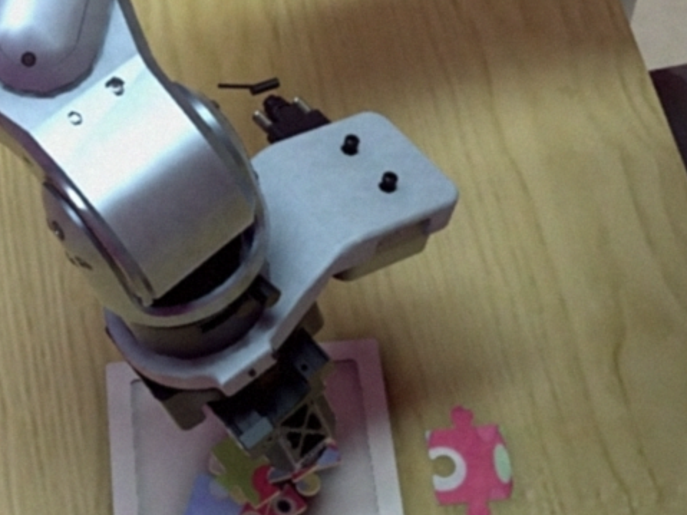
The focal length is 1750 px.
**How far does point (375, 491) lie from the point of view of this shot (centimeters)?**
68.2

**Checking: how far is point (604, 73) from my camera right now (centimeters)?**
78.2

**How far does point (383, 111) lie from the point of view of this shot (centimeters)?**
77.0

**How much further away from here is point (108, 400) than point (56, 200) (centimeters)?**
21.1

